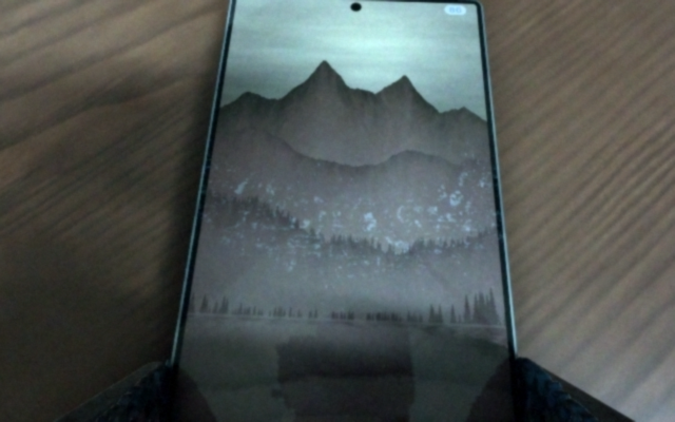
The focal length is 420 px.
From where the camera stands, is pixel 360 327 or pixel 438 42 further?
pixel 438 42

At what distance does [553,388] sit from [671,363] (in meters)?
0.070

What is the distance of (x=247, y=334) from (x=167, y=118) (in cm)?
7.6

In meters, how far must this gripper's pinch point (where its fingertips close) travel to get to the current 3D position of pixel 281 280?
0.027

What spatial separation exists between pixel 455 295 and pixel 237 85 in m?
0.081

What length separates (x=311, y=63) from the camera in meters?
0.121

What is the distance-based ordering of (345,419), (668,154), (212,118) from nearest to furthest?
1. (345,419)
2. (212,118)
3. (668,154)

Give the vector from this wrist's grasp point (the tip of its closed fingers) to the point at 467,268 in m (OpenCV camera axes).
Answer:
(0.030, -0.025, 0.004)

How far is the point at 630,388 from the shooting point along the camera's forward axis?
0.115 metres

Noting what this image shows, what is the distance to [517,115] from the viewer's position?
13.9 centimetres

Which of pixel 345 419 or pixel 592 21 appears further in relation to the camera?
pixel 592 21

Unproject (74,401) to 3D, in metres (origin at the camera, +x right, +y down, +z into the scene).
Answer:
(-0.068, 0.049, 0.107)

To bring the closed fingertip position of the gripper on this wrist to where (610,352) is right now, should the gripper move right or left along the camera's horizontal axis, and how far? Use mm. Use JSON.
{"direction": "right", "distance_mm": 76}

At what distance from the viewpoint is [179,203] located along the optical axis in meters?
0.124

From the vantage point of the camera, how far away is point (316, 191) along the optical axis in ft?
0.352

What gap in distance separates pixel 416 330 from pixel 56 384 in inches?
3.68

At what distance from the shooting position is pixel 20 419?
105 millimetres

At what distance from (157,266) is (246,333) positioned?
0.040 meters

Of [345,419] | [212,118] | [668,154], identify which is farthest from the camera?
[668,154]

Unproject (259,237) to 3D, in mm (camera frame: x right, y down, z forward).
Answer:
(-19, 7, 103)

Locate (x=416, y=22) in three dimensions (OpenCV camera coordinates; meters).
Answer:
(0.024, -0.057, 0.126)

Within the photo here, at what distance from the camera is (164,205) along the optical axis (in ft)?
0.405

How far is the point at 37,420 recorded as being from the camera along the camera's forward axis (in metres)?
0.105

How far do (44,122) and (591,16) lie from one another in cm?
19.0

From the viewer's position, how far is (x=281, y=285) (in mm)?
99
